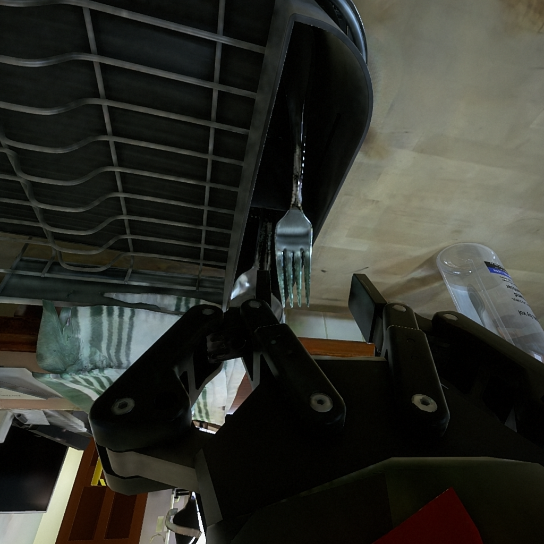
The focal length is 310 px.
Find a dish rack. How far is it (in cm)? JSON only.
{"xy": [32, 277], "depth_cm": 35.5}
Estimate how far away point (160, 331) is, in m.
0.357
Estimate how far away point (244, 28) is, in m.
0.212
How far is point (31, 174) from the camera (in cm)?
30.8
